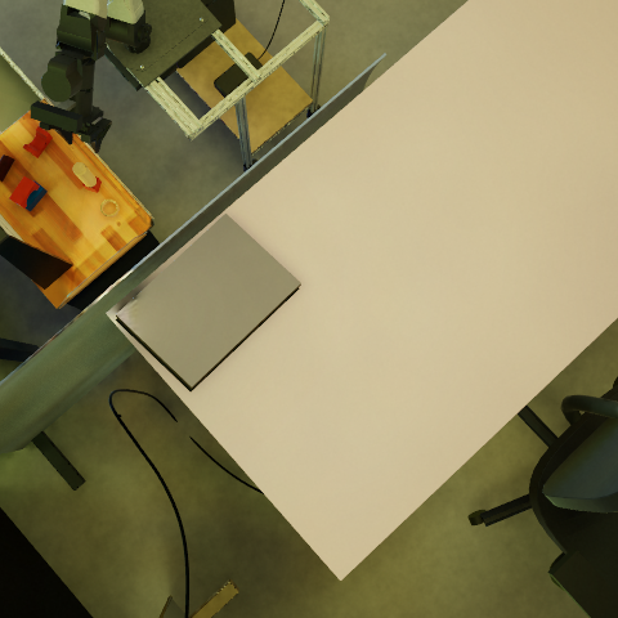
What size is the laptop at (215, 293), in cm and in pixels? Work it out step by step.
Physical span ≈ 30.8 cm
Edge pixels: (151, 354), (263, 248)
Span in pixels = √((263 - 151)² + (354 - 248)²) = 154 px
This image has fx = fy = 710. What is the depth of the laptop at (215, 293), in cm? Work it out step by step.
Distance = focal length · physical span / span in pixels = 710 · 30.8 / 154 = 142.0 cm
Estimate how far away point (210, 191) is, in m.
2.179
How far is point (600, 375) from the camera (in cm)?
213.8
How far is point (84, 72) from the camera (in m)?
1.317
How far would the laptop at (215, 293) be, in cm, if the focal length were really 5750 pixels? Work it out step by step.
Distance = focal length · physical span / span in pixels = 5750 · 30.8 / 154 = 1150.0 cm
